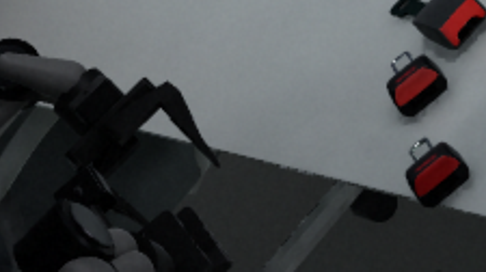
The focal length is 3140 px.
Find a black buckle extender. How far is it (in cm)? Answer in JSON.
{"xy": [415, 91], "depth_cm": 284.7}
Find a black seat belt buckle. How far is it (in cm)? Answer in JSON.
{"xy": [454, 18], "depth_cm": 288.4}
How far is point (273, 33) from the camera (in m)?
3.148
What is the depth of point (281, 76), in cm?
307.0
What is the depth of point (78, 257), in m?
2.463
